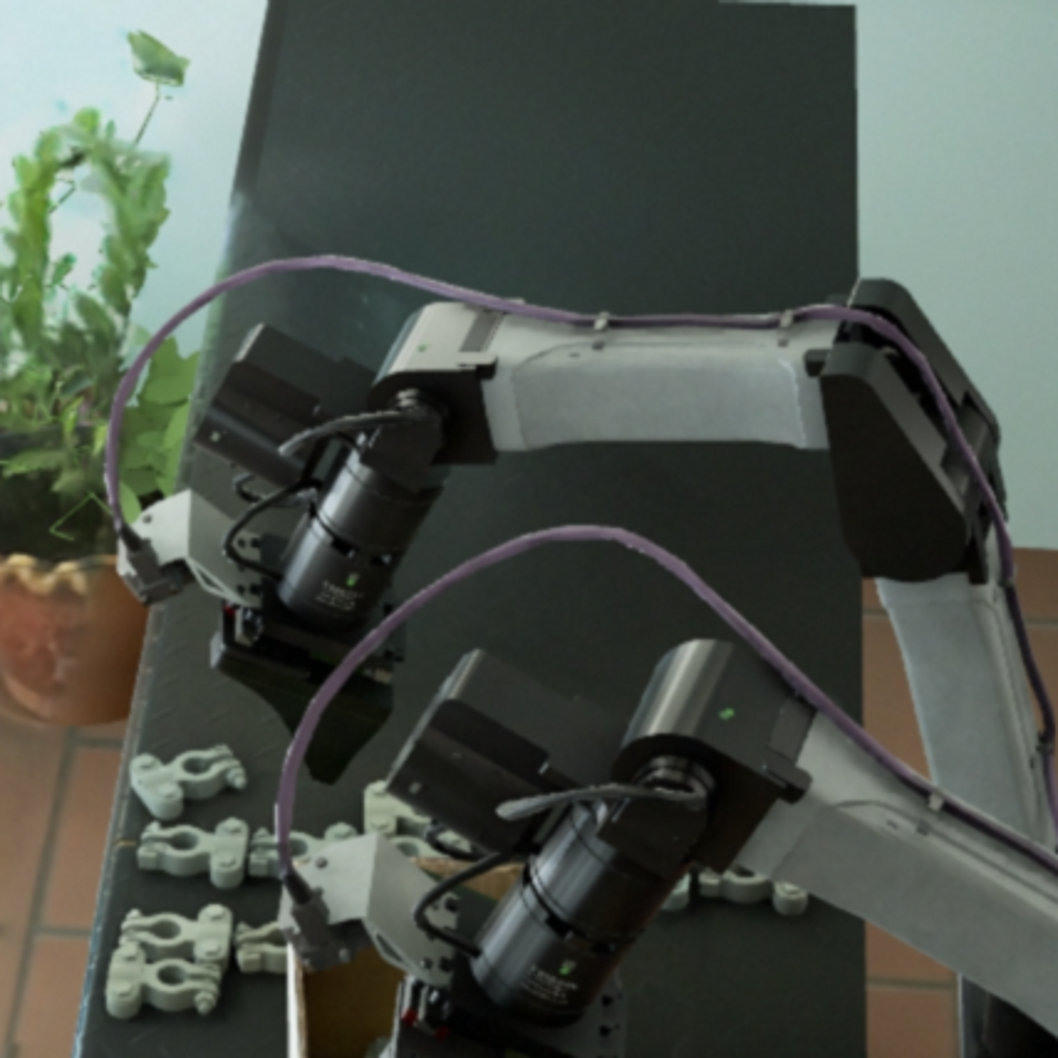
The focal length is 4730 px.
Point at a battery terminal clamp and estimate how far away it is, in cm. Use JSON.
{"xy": [137, 987], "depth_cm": 262.3}
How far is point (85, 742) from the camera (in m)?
4.428
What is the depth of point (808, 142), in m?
3.355
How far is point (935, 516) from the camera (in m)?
2.324
